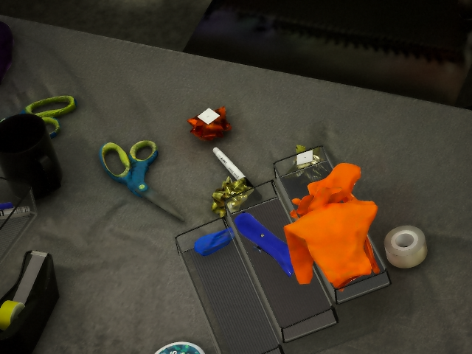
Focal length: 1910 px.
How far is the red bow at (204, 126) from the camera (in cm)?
278.8
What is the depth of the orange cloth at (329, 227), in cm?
244.1
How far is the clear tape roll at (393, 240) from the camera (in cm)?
266.5
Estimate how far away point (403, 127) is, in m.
2.701
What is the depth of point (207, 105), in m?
2.815
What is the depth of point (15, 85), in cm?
293.3
